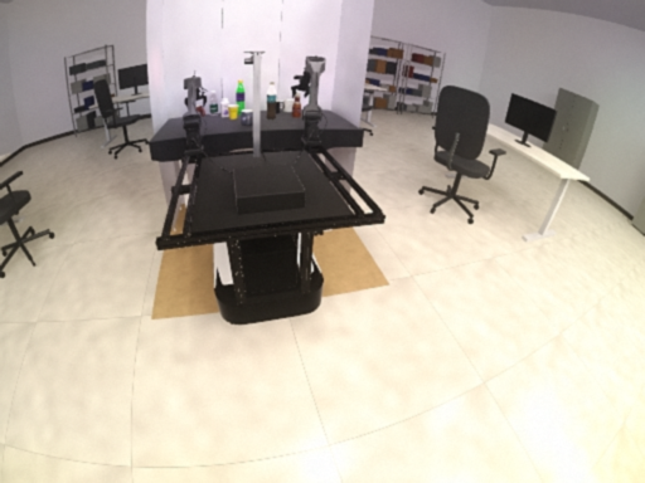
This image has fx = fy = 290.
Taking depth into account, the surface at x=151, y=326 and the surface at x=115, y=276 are 54.2 cm apart.
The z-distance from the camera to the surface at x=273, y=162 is 123.9 cm.
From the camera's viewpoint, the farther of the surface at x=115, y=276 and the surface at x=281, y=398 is the surface at x=115, y=276.
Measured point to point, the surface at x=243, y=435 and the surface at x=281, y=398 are 23.0 cm apart.
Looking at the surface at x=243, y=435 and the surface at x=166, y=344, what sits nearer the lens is the surface at x=243, y=435.
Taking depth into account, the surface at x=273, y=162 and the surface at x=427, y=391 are 124.4 cm apart.
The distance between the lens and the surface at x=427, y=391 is 110.9 cm.
